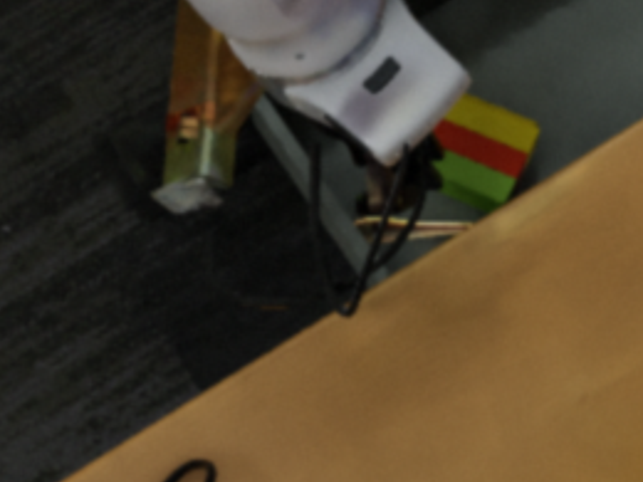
Question: Which is closer: the striped toy block at (490, 156), point (426, 317)?
Answer: point (426, 317)

Question: From where the camera sits, does point (97, 191) lie nearer than point (515, 45)? Reply YES or NO.
Answer: NO

Question: Work out how far point (537, 139) is from the camera's viewpoint.
Answer: 1.15m

Question: Depth estimate for point (265, 226), please.
Answer: 1.98m

Question: Camera-to-point (40, 216) range?
Answer: 2.00m

Question: What depth would a depth sensor at the camera report for point (142, 270)?
Answer: 1.97m

